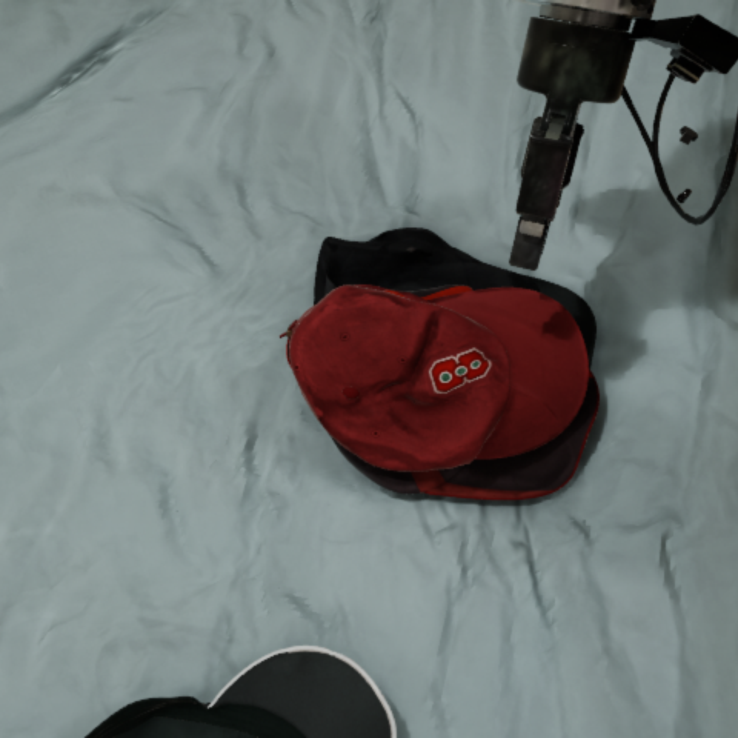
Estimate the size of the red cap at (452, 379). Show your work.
True size ≈ 24.9 cm
Endpoints: (295, 376), (587, 382)
Size in the image = √((587 − 295)² + (382 − 376)²) = 292 px
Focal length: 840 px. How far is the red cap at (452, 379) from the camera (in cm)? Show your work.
Distance = focal length × true size / size in the image = 840 × 24.9 / 292 = 71.6 cm
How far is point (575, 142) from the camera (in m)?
0.601
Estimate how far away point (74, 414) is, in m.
0.861
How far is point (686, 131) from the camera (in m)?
0.464
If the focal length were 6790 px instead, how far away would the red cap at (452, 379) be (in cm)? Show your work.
Distance = focal length × true size / size in the image = 6790 × 24.9 / 292 = 579.0 cm
